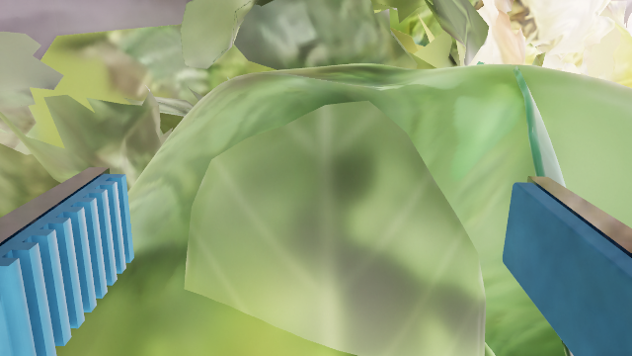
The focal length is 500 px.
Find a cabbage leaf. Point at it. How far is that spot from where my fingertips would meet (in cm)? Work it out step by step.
Where the fingertips would meet: at (317, 218), depth ≈ 9.0 cm
Cabbage leaf: at (336, 260), depth ≈ 8.8 cm
Ahead = object depth - fingertip depth = 8.8 - 9.0 = -0.2 cm
Right of the fingertips ≈ 0.3 cm
Down from the fingertips ≈ 0.7 cm
Total distance = sqrt(ahead^2 + right^2 + down^2) = sqrt((-0.2)^2 + 0.3^2 + 0.7^2) = 0.8 cm
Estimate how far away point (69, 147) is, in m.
0.144
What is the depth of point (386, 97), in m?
0.125
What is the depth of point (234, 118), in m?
0.114
